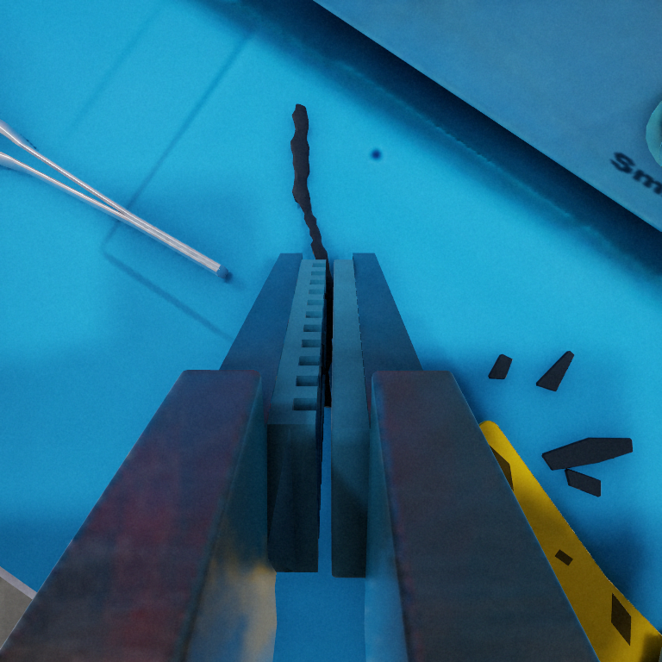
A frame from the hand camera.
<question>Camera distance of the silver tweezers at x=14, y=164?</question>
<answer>roughly 10.2 cm</answer>
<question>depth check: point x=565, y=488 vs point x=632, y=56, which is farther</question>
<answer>point x=565, y=488</answer>
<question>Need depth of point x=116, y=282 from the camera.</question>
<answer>roughly 10.7 cm</answer>
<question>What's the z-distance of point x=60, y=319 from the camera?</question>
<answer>roughly 10.6 cm</answer>
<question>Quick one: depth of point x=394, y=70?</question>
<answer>roughly 11.0 cm</answer>
